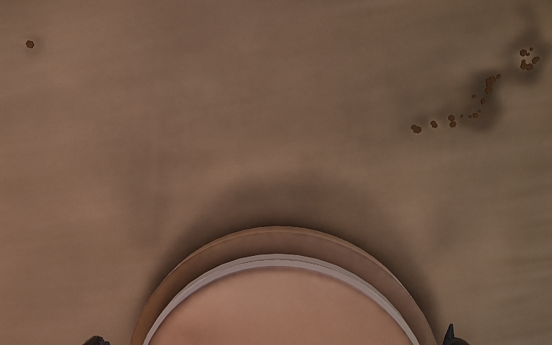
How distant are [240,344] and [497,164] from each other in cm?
9.8

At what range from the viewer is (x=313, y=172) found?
11.2cm

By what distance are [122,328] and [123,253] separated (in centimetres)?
2.7

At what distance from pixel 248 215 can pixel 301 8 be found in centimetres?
6.9

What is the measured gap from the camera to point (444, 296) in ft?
0.38

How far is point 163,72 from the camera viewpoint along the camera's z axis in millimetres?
111

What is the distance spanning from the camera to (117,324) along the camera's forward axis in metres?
0.12

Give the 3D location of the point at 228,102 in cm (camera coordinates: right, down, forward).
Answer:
(-1.5, -2.3, 11.1)

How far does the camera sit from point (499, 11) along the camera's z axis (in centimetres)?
10.5

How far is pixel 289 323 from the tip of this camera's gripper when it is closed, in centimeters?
0.8

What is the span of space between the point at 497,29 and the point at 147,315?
0.14 m

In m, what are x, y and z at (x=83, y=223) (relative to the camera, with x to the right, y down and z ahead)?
(-0.067, 0.018, 0.117)

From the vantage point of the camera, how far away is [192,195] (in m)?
0.11

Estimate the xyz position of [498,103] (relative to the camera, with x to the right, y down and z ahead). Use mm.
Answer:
(71, -22, 108)

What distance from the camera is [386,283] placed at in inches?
4.11

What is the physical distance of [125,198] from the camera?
11.5 centimetres

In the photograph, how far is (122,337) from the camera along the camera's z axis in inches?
4.75

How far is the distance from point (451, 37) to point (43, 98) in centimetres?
13.4

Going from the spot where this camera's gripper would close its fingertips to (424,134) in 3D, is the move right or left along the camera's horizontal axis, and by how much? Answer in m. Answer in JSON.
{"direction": "right", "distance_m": 0.048}

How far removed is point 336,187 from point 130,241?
0.07 m

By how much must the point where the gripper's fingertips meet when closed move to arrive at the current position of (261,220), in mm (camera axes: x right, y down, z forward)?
(-5, -34, 20)
